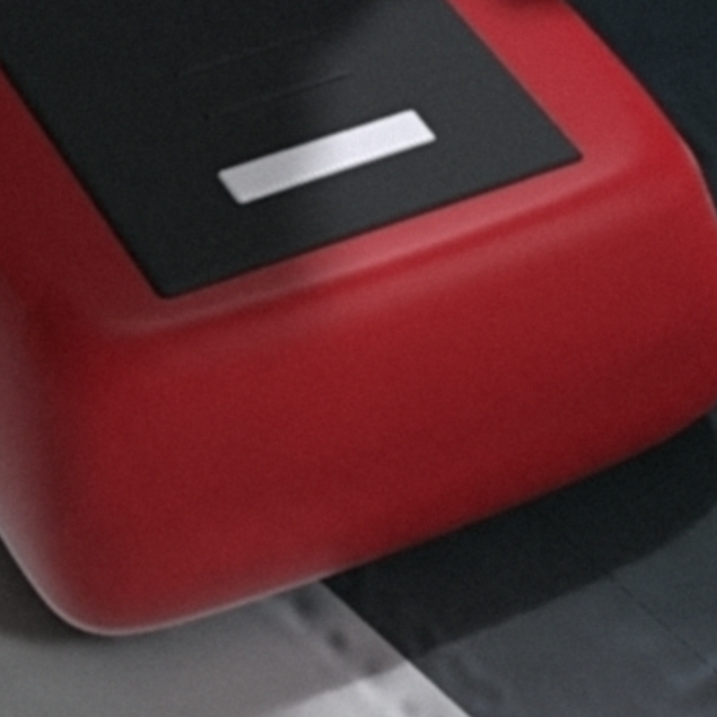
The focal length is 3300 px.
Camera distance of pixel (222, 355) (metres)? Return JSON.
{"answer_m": 0.341}

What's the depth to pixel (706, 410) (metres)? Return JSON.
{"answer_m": 0.377}

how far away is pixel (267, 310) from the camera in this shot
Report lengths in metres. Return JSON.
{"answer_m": 0.343}

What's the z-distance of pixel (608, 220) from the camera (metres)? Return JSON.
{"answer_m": 0.357}

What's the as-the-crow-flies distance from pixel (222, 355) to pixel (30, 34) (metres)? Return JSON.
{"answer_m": 0.054}

